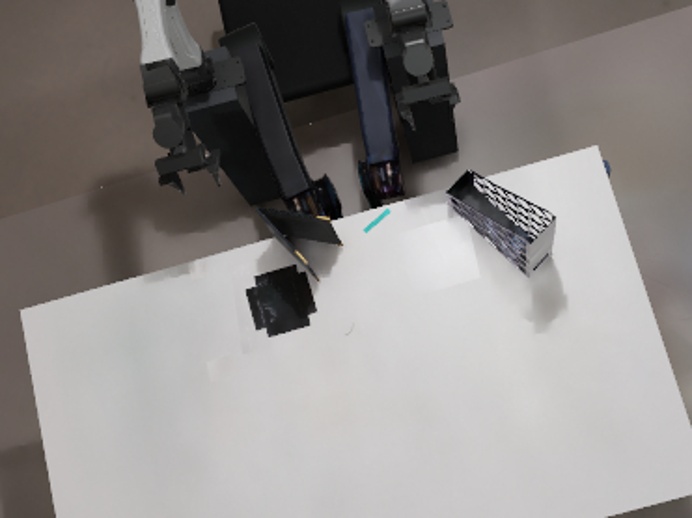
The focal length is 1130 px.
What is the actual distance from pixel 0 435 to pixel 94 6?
1.37m

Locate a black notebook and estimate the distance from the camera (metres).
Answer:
[308, 226], 2.398 metres

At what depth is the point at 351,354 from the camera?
2.45 m

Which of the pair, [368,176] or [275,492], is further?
[368,176]

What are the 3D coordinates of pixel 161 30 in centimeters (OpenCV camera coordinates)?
(-36.2, -44.8, 221.4)

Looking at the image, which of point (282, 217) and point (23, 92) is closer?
point (282, 217)

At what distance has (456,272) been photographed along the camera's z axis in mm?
2464

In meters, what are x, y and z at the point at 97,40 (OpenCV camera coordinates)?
(-0.786, -0.695, 3.581)

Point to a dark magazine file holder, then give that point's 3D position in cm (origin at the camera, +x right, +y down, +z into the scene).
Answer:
[465,200], at (26.5, -13.0, 249.8)

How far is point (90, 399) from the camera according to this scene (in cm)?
250.9

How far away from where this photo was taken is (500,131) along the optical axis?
3.32 m

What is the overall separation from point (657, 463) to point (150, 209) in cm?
175.1

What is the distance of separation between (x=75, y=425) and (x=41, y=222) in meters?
1.12

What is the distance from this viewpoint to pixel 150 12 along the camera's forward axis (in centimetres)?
222.3

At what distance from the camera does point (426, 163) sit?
3.33 m

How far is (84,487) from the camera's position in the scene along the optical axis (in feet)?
8.08

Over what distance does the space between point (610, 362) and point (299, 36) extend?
1227mm

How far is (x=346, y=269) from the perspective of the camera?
250.1 centimetres

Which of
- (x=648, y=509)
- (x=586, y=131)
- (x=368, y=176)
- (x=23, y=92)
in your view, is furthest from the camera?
(x=23, y=92)
